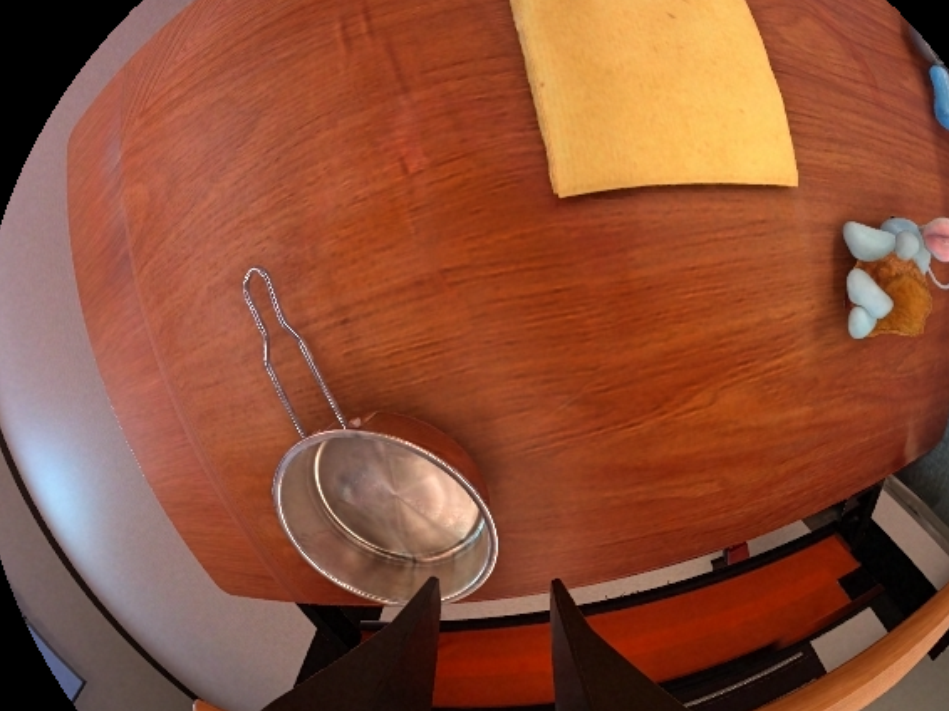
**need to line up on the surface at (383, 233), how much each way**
4.2 cm left and 12.1 cm up should do it.

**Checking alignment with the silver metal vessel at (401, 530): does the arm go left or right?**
Easy: left.

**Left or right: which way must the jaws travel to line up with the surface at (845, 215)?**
Looks like right.

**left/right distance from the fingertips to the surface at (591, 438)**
Roughly 3.8 cm right for the surface at (591, 438).

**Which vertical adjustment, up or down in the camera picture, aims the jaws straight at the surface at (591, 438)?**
Up, in the image.

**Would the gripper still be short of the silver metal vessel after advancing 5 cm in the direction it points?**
yes

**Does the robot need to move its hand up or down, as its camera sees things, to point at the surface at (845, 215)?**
Move up in the image.

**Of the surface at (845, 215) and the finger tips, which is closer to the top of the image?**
The surface at (845, 215) is nearer the top of the image than the finger tips.

